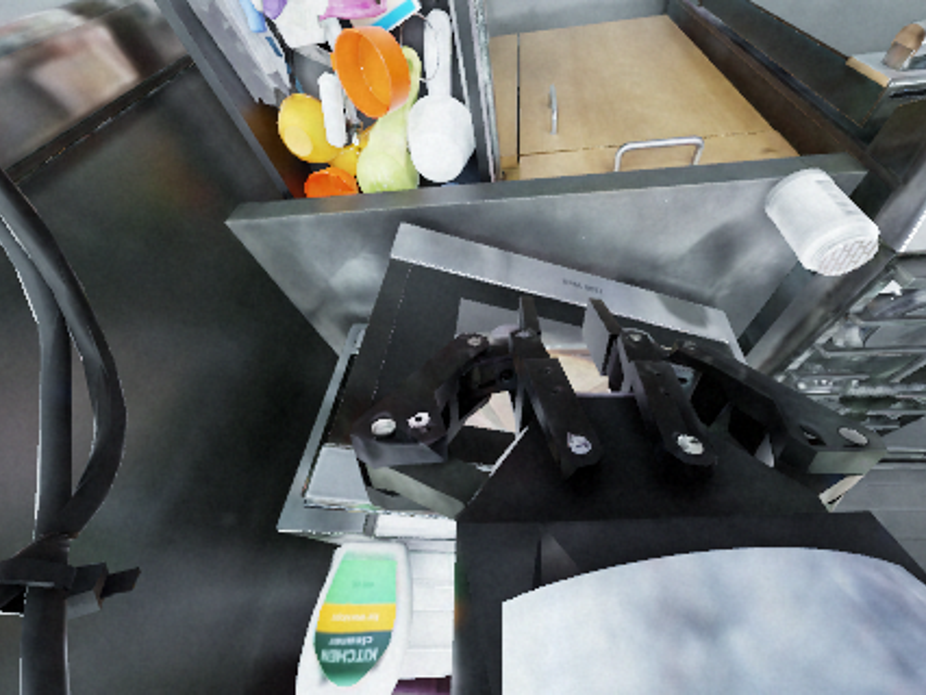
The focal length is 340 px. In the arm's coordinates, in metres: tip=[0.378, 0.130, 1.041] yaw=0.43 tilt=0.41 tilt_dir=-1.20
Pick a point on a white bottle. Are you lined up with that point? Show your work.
White bottle: at (827, 209)
Spot straight below the gripper: above the picture
Offset right in the picture ~ 0.255 m
Offset up in the picture ~ -0.042 m
Picture right, in the arm's axes = (cos(yaw), sin(yaw)) = (cos(0.43), sin(0.43)) = (0.909, 0.417)
Picture up, in the arm's axes = (-sin(yaw), cos(yaw)) = (-0.417, 0.909)
Move = offset right * picture right + offset up * picture up = 0.255 * (0.909, 0.417) + (-0.042) * (-0.417, 0.909) = (0.249, 0.068) m
New position = tip + move = (0.378, 0.130) + (0.249, 0.068) = (0.627, 0.198) m
Length of the move = sqrt(0.249**2 + 0.068**2) = 0.258 m
Lined up (within 0.02 m)? 0.258 >= 0.02, so no
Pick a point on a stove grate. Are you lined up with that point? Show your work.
Stove grate: at (924, 270)
Spot straight below the gripper: above the picture
Offset right in the picture ~ 0.365 m
Offset up in the picture ~ -0.083 m
Picture right, in the arm's axes = (cos(yaw), sin(yaw)) = (cos(0.43), sin(0.43)) = (0.909, 0.417)
Picture up, in the arm's axes = (-sin(yaw), cos(yaw)) = (-0.417, 0.909)
Move = offset right * picture right + offset up * picture up = 0.365 * (0.909, 0.417) + (-0.083) * (-0.417, 0.909) = (0.366, 0.077) m
New position = tip + move = (0.378, 0.130) + (0.366, 0.077) = (0.744, 0.207) m
Length of the move = sqrt(0.366**2 + 0.077**2) = 0.374 m
Lined up (within 0.02 m)? 0.374 >= 0.02, so no
